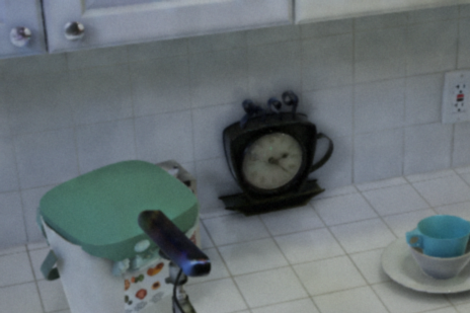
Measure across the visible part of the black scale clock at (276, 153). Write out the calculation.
Real size ≈ 22.3 cm
Endpoints: (272, 211), (280, 103)
Size in the image = √((280 − 272)² + (211 − 103)²) = 108 px
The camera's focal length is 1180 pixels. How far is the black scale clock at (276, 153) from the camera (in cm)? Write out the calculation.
Distance from the camera = focal length × real size / size in the image = 1180 × 22.3 / 108 = 243.6 cm
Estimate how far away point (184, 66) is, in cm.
218.6
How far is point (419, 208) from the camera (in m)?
2.350
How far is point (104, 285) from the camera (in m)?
1.862
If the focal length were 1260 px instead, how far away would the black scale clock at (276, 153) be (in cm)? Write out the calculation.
Distance from the camera = focal length × real size / size in the image = 1260 × 22.3 / 108 = 260.2 cm
